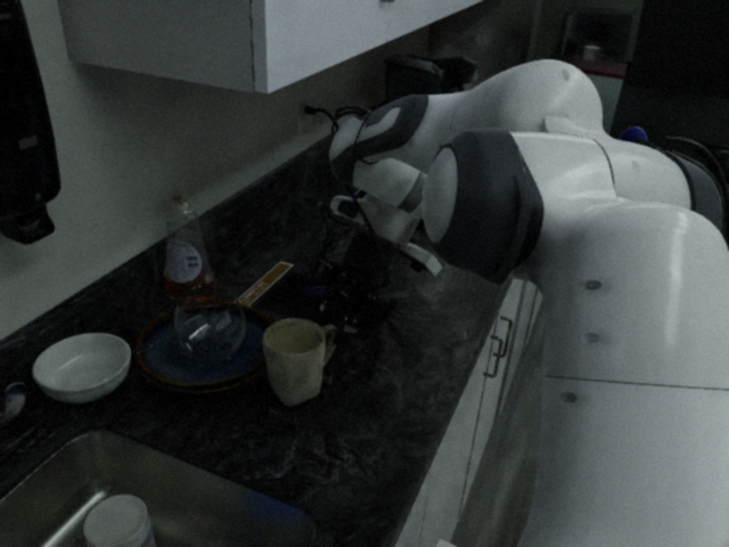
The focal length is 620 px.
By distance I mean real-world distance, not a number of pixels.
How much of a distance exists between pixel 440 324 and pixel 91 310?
2.016 feet

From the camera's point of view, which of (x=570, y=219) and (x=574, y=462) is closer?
(x=574, y=462)

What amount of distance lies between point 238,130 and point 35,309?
583 millimetres

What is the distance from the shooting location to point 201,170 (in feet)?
4.086

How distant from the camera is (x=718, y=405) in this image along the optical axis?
312 mm

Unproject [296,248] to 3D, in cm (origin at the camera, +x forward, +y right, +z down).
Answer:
(138.3, -15.2, -5.5)

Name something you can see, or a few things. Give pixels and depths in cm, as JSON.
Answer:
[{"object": "faucet handle", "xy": [15, 399], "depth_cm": 81.5}, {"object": "clear soap bottle", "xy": [191, 262], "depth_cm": 114.0}, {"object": "clear cup", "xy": [205, 319], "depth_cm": 93.0}, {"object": "cream mug", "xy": [294, 342], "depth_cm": 98.2}, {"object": "white bowl", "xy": [72, 365], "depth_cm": 99.1}]

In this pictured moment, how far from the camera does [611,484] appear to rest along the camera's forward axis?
12.40 inches

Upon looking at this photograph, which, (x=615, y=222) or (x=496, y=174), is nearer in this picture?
(x=615, y=222)

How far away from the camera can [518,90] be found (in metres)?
0.481

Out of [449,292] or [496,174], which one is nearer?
[496,174]

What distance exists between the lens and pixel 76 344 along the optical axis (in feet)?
3.271

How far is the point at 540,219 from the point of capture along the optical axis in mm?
386

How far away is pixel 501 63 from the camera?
2327mm

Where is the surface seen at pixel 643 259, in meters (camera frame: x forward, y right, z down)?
(0.329, 0.149, -0.008)

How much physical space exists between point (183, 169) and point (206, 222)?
135 millimetres

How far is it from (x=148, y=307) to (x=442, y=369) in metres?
0.561

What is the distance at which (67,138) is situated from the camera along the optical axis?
36.28 inches
